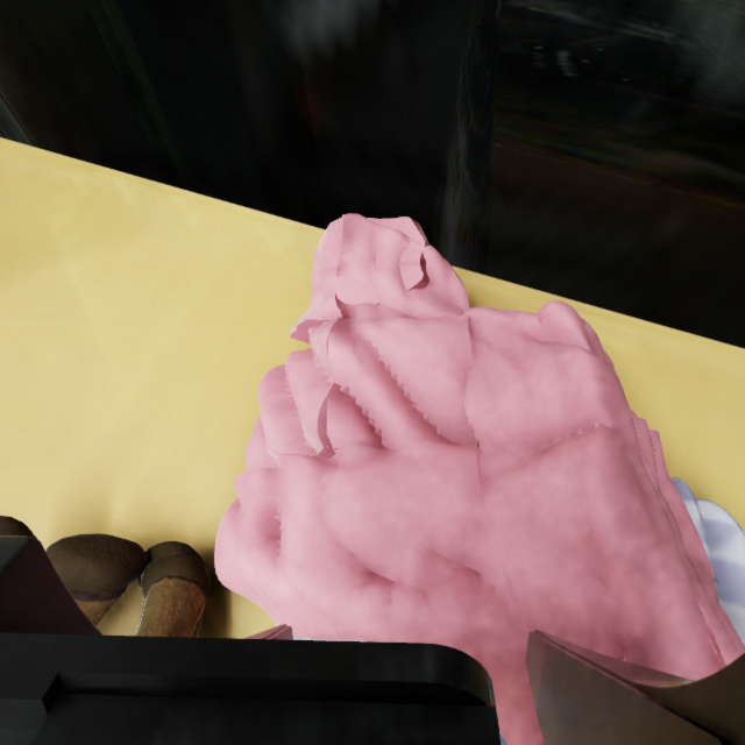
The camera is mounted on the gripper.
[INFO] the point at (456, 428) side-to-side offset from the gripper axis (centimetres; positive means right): 2.0
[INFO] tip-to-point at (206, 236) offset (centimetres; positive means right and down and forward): [-13.4, -4.1, 28.1]
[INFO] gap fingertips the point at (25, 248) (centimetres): 37.8
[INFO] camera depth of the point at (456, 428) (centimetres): 24.5
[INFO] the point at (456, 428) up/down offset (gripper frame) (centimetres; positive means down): -0.2
